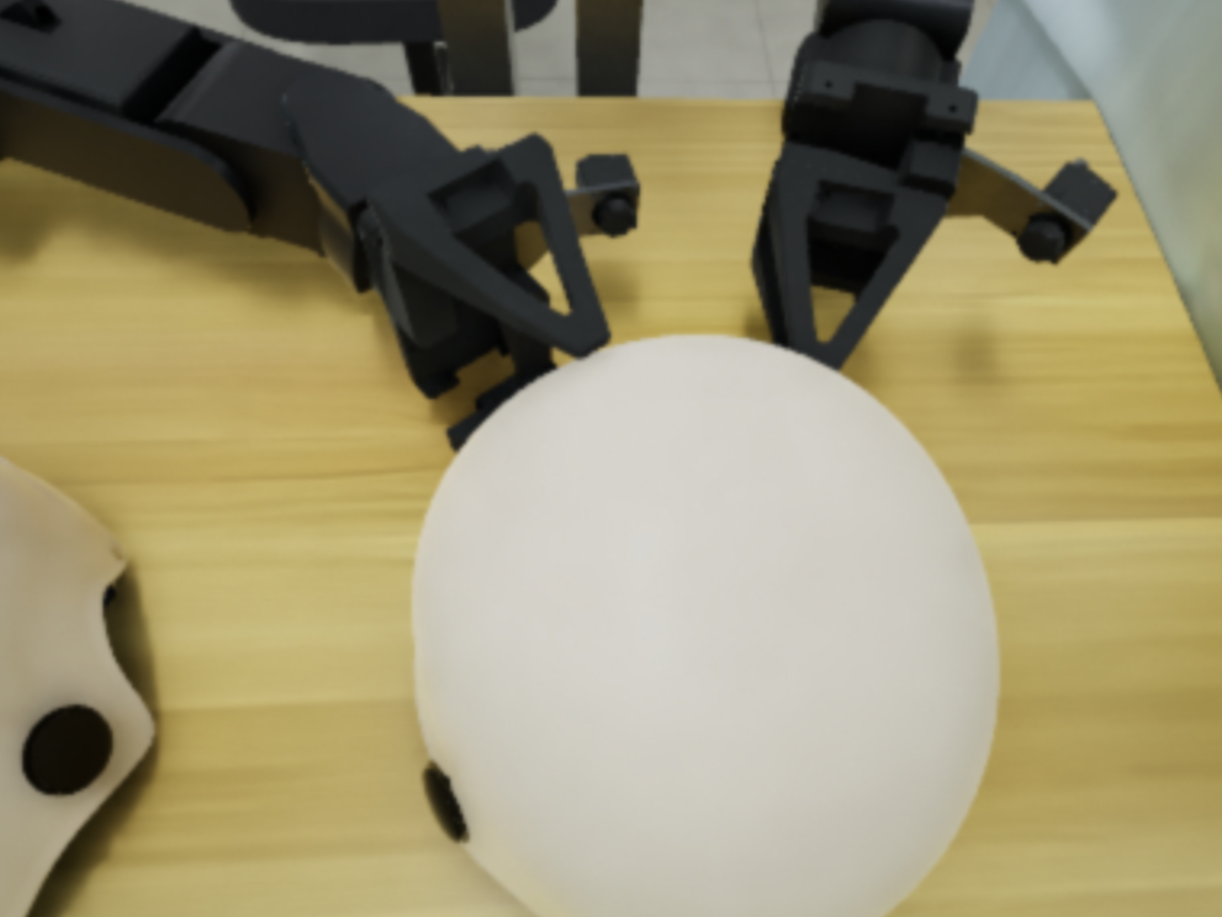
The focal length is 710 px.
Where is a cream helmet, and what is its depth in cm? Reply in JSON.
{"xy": [747, 770], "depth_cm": 18.5}
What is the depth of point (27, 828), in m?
0.252
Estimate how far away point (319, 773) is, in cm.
30.6
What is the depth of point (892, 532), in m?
0.200
